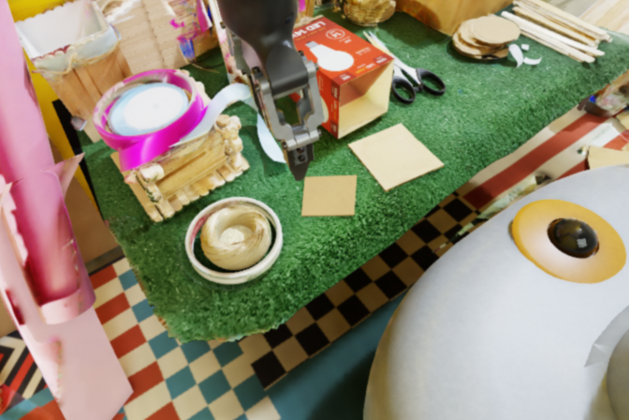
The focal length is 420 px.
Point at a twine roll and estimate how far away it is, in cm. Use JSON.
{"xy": [229, 226], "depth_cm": 40.5}
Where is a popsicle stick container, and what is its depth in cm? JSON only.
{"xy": [84, 46], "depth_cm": 43.0}
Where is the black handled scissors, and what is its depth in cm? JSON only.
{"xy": [414, 73], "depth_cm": 52.9}
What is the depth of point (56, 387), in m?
0.530
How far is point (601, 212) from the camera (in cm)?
41.6
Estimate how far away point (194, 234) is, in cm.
40.5
